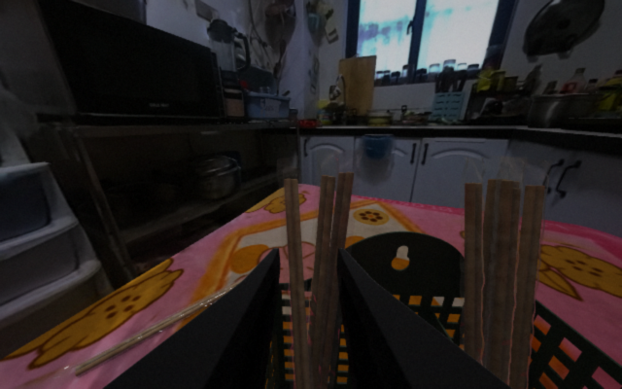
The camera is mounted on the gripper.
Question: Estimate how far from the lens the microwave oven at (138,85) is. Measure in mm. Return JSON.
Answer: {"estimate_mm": 612}

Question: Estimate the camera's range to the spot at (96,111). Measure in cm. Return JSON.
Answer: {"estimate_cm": 54.2}

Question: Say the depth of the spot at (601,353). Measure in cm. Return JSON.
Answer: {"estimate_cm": 10.0}

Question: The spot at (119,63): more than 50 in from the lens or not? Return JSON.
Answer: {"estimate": false}

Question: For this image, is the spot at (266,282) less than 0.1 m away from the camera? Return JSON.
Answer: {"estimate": true}

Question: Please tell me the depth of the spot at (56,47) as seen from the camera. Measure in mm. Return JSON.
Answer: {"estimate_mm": 465}

